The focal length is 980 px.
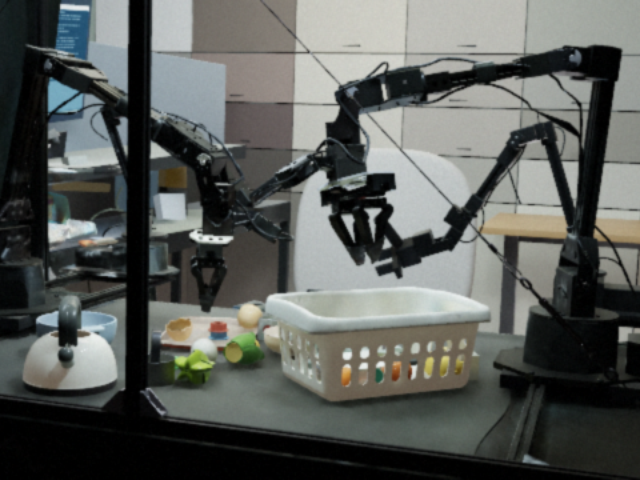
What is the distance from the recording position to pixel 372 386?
128.9cm

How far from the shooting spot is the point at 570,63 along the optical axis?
1310 mm

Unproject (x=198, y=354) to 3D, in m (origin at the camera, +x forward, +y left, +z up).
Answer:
(1.334, 0.166, -0.155)

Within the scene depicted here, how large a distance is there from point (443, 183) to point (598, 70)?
108.8cm

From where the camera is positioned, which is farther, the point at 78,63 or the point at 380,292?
the point at 78,63

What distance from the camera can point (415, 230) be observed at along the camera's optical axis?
2.408 metres

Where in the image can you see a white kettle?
(60, 356)

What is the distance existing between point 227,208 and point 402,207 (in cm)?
97.7

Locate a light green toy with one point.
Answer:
[195,371]

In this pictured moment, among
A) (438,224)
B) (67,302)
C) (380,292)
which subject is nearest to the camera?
(67,302)

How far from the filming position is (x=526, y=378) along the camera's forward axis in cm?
133.8

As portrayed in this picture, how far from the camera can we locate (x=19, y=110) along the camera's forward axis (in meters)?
1.601

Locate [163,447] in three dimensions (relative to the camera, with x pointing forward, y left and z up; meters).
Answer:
(1.109, 0.178, -0.235)

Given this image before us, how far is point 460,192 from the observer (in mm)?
2386

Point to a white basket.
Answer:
(311, 319)

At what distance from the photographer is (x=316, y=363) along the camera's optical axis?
4.352 feet

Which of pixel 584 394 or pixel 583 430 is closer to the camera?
pixel 583 430

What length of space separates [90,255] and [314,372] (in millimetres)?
1020

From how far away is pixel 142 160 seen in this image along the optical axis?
1.089 metres

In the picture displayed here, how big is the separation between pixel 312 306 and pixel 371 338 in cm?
16.7
